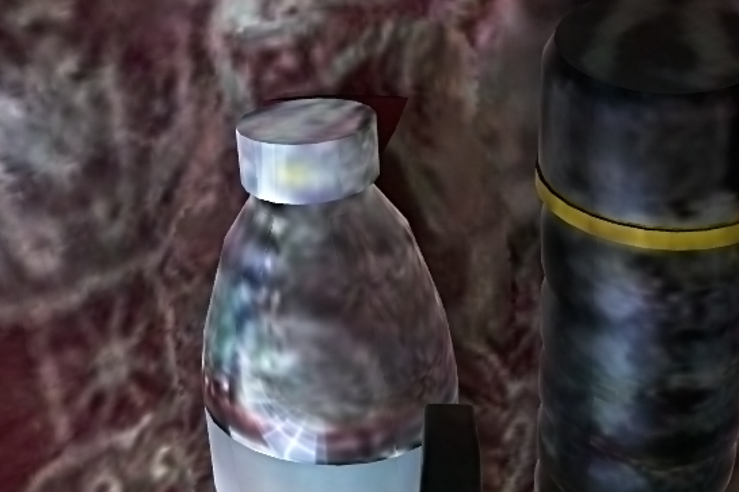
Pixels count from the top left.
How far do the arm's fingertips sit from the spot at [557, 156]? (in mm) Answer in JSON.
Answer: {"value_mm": 83}
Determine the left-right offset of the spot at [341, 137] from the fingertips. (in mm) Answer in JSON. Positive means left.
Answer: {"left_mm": 47}
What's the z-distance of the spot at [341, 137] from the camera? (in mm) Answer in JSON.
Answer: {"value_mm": 234}
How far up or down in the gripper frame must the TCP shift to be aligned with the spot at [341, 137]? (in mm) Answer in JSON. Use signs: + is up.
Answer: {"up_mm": 36}
